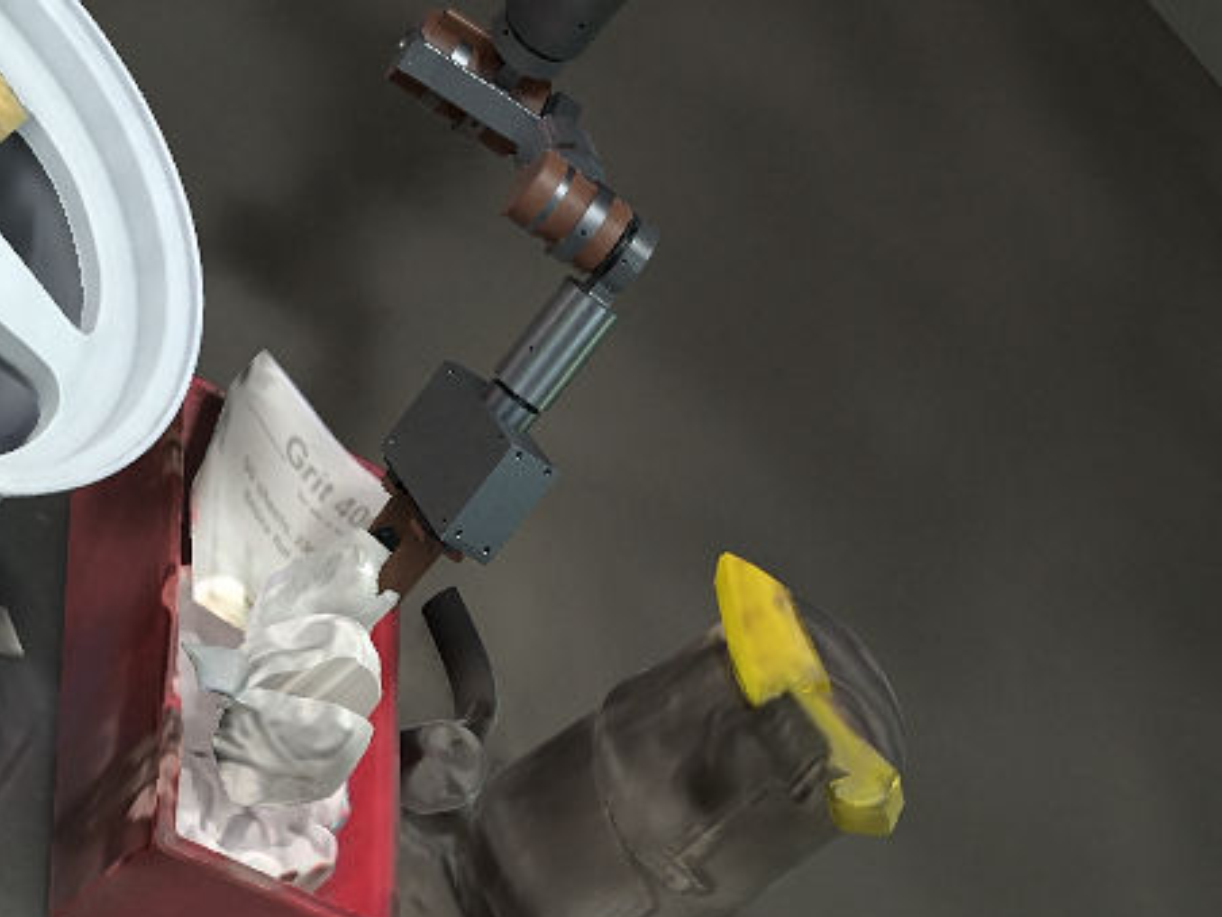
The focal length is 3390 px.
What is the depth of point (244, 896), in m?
2.32
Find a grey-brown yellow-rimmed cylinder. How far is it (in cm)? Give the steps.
Location: (615, 877)
Opposite edges: (494, 911), (889, 686)
Span in pixels = sqrt((889 - 494)**2 + (911 - 686)**2) = 455 px
Real span ~ 35.8 cm
Depth = focal length * real span / span in pixels = 3390 * 35.8 / 455 = 266.7 cm
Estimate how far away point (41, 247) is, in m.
2.22
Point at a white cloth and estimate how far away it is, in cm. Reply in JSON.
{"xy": [298, 731], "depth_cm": 231.6}
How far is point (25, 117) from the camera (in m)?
2.16
